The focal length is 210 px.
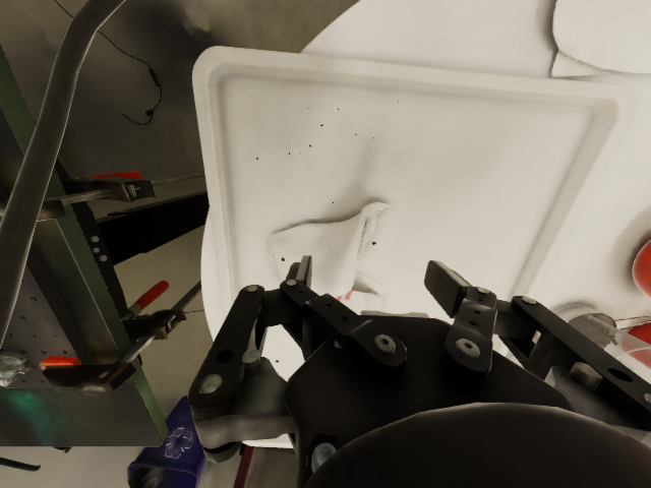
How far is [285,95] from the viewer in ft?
0.77

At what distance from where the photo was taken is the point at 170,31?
0.77 metres

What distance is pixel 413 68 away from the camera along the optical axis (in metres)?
0.21

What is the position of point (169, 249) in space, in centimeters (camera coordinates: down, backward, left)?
(2.9, -108.2, 79.8)

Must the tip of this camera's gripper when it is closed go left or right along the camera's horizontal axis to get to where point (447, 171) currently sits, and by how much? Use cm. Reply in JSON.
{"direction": "right", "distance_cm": 11.9}

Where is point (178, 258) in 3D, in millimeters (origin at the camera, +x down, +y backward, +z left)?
(77, -1100, 764)

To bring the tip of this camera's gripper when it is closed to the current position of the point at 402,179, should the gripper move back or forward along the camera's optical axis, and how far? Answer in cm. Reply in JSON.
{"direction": "forward", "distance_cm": 9.9}

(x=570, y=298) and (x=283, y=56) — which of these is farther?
(x=570, y=298)

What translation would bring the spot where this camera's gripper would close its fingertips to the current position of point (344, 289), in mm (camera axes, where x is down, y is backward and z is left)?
(31, -48, 13)

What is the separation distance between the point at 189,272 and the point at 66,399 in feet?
2.95

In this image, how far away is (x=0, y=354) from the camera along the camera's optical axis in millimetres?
250

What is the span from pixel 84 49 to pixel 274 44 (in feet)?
3.26

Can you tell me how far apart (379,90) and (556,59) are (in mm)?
185

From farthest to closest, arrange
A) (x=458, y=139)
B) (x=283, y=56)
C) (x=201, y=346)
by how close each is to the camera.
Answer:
(x=201, y=346) → (x=458, y=139) → (x=283, y=56)

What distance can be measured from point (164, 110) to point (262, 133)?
37.12 inches

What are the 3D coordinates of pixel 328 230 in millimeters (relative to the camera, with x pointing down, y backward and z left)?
(-17, -262, -3)

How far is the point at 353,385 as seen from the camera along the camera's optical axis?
2.44 inches

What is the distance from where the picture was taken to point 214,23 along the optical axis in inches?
30.12

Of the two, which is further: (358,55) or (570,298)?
(570,298)

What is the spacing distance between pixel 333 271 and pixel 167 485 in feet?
6.39

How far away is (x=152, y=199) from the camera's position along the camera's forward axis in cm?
99.2

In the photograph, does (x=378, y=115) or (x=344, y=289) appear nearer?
(x=344, y=289)

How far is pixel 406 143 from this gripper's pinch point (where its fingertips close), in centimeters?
17.1

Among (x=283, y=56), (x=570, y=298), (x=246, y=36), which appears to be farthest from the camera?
(x=246, y=36)

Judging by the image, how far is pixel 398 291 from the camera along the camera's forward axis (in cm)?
32.6

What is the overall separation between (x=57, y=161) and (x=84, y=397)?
32.5cm

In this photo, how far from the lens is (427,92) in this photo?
8.97 inches
